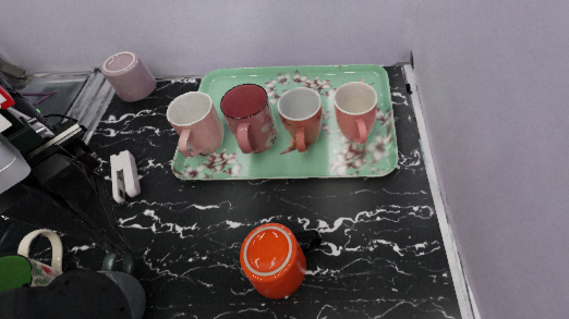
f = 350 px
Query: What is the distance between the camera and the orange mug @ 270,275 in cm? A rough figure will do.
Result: 47
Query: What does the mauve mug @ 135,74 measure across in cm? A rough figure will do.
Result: 9
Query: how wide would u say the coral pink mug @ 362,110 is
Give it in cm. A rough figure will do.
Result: 8
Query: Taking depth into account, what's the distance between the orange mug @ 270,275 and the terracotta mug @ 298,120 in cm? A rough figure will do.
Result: 25
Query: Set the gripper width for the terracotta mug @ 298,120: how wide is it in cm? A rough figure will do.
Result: 8
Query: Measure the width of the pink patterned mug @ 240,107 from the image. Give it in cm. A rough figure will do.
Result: 9
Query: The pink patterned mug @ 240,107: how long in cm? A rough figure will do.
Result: 14
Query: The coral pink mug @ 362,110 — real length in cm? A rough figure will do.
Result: 12
